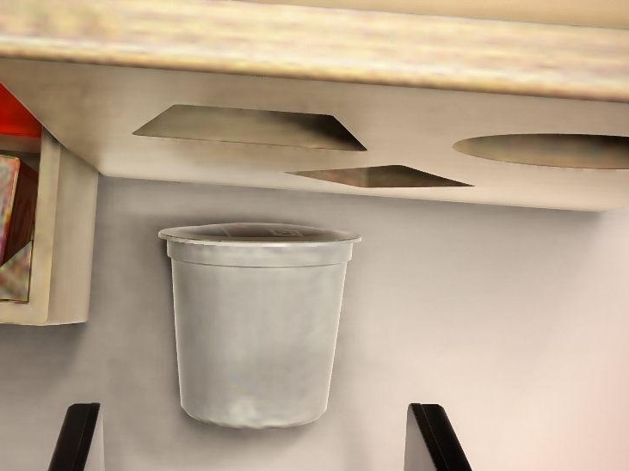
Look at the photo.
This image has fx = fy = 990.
Prompt: Say how the jaws should travel, in their own frame, to arrive at the small grey cup. [meters]
Response: 0.006 right, 0.010 up, 0.039 forward

Prompt: Say how the jaws should travel, in their own frame, to arrive at point (595, 269). [meters]
Response: 0.096 right, 0.006 up, 0.084 forward

